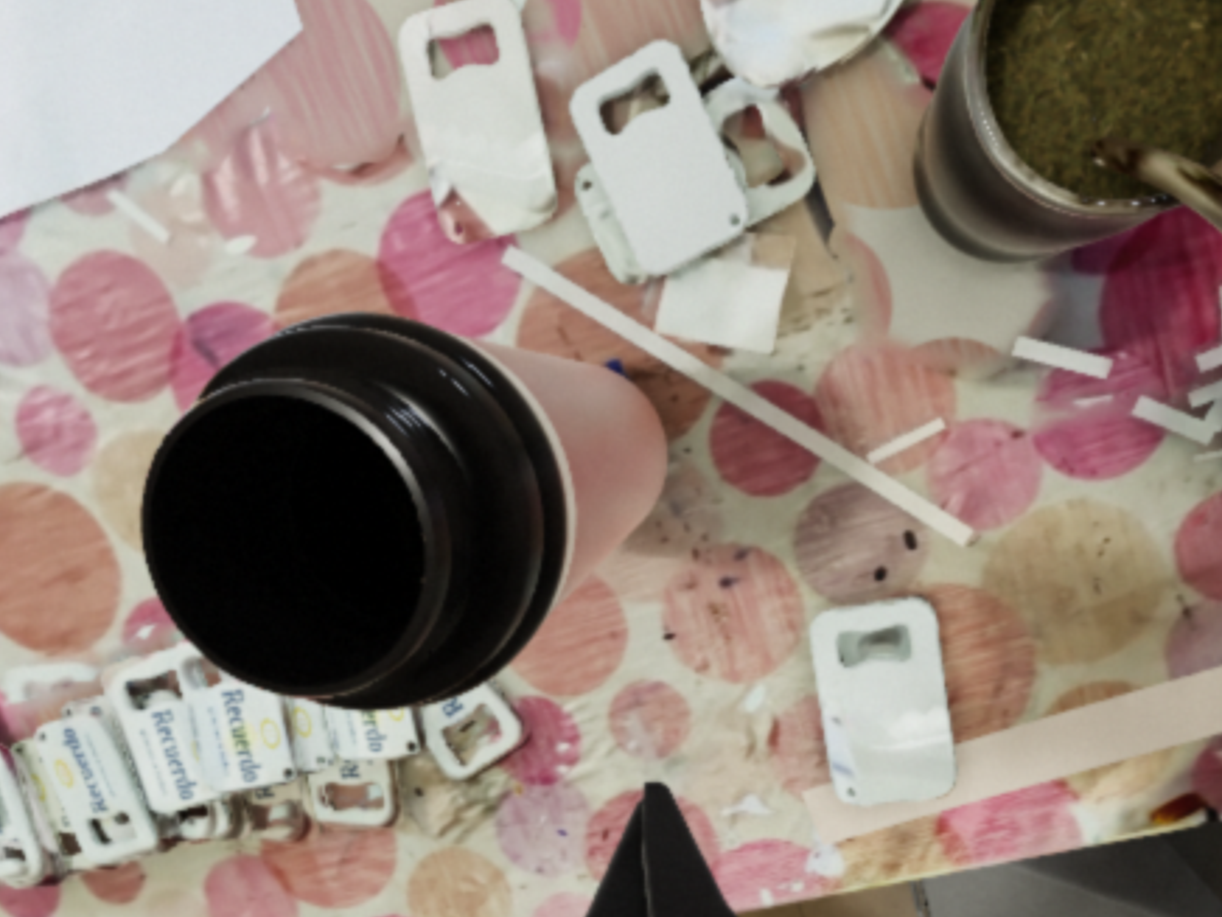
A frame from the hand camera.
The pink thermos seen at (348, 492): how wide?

It measures about 8.6 cm.

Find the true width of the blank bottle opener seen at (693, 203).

Just about 4.5 cm.

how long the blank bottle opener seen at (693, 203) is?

Around 7.5 cm long.

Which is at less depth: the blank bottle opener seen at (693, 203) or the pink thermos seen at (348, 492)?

The closer one is the pink thermos.

